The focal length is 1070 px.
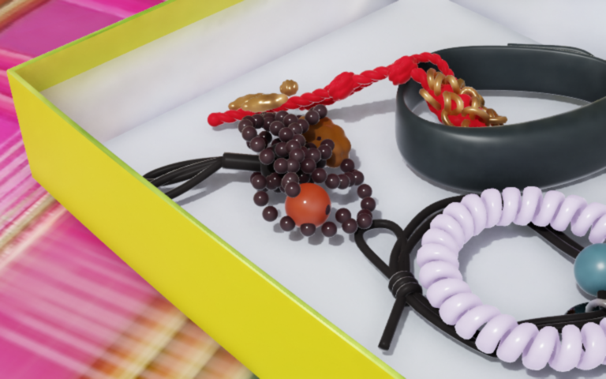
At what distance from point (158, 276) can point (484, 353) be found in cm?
7.5

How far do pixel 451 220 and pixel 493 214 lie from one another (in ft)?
0.040

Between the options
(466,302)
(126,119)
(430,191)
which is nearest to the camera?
(466,302)

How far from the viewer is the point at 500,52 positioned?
298 mm

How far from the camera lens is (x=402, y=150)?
11.02 inches

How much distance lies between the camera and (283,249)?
0.259 meters

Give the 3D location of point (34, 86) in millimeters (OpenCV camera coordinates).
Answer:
(-68, -26, 271)

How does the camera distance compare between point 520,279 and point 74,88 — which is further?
point 74,88

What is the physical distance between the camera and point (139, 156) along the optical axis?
0.949 ft

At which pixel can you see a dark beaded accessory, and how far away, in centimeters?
[314,150], 26.2 centimeters

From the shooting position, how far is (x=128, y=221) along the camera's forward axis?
0.801 feet

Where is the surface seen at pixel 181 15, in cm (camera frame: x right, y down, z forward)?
(-3.3, -4.8, 29.5)

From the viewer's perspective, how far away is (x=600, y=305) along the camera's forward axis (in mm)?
228

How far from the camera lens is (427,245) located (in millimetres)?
238

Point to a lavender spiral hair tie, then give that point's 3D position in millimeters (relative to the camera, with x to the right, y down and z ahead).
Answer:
(452, 312), at (32, 26, 226)

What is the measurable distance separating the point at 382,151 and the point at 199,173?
0.052 m

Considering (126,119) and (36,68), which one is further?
(126,119)

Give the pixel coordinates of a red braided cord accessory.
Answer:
(450, 109)

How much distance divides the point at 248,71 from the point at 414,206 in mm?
78

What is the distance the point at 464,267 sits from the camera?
25.3 cm
